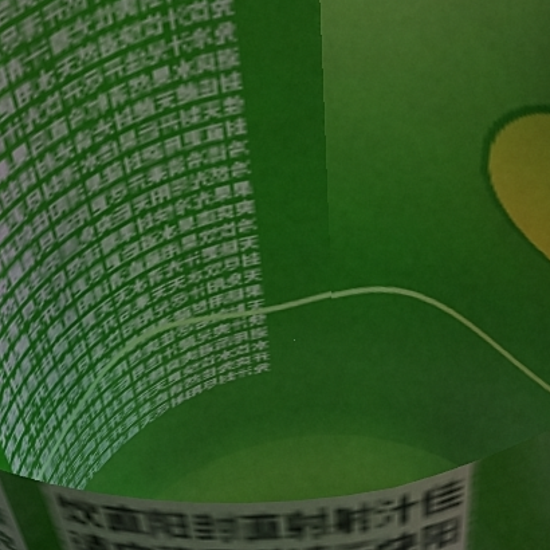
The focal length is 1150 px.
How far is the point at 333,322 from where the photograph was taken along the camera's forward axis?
0.136 meters

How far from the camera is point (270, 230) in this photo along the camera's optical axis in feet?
0.401

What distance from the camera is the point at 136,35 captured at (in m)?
0.098

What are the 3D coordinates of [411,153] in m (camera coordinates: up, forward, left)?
(0.012, 0.112, -0.013)

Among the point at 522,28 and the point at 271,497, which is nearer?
the point at 522,28

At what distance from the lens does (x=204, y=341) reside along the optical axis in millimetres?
134

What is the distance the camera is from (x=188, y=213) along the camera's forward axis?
117 millimetres

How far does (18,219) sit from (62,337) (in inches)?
0.70

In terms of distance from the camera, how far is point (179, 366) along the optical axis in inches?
5.32

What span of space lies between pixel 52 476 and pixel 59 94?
0.046 meters

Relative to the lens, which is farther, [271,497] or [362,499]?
[271,497]

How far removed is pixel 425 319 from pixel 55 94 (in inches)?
2.10

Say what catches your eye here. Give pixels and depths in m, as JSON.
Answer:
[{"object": "green cut bottle cup", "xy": [435, 487], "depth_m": 0.052}]

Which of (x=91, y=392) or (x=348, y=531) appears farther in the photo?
(x=91, y=392)

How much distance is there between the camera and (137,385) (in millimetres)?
132

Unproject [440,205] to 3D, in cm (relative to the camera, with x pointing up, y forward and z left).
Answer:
(0.7, 11.6, -1.7)

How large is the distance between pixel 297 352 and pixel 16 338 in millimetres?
43

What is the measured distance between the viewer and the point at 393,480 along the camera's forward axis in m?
0.166
